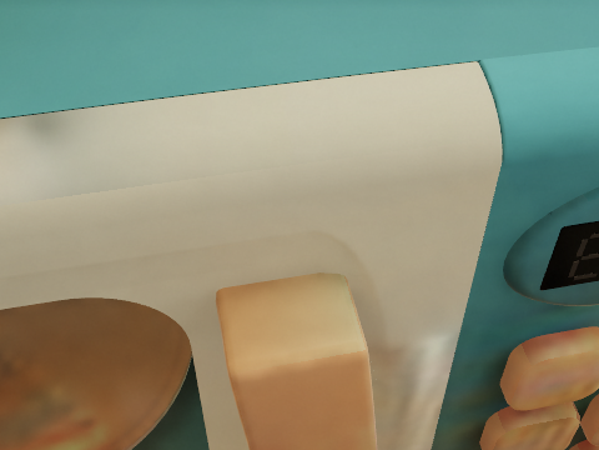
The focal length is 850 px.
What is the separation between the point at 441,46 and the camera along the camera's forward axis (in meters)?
0.106

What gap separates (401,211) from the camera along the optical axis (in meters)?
0.105

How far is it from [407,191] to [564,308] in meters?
0.044

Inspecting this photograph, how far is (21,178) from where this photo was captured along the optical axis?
0.093 metres

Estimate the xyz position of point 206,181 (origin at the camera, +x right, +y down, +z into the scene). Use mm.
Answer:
(-10, -5, 96)

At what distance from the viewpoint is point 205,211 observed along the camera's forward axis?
98 mm

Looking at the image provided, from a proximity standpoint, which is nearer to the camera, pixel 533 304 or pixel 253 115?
pixel 253 115

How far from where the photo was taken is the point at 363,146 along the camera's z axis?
0.098m

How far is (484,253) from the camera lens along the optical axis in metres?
0.116

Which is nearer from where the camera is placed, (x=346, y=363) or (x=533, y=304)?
(x=346, y=363)

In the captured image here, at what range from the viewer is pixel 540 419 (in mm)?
152

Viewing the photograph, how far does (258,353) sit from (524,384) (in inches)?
2.10

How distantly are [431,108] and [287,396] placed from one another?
41 millimetres

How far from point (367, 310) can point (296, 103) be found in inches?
1.44

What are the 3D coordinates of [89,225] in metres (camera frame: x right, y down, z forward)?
(-0.024, 0.000, 0.096)

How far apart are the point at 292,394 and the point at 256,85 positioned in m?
0.039

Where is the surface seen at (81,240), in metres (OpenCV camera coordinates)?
(-0.025, 0.002, 0.097)

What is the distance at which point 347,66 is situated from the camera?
0.338 feet

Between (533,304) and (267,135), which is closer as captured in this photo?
(267,135)

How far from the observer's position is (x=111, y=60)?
0.104m
